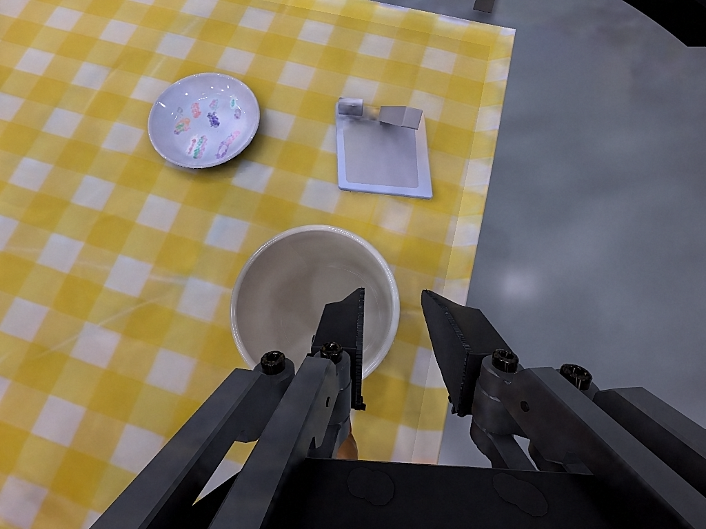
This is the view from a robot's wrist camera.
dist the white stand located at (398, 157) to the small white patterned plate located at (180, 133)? I'd say 190 millimetres.
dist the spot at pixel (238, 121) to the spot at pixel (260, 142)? I'd say 28 millimetres.
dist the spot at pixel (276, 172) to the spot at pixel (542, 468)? I'd say 240 millimetres.
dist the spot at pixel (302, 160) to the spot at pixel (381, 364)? I'd say 180 millimetres.
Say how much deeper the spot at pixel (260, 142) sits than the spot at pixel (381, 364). Roughly 42 millimetres.
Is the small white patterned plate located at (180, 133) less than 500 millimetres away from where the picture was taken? yes
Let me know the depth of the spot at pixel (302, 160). The camera is 239 millimetres from the spot at pixel (302, 160).
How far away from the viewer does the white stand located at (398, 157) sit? It's about 234 millimetres away.
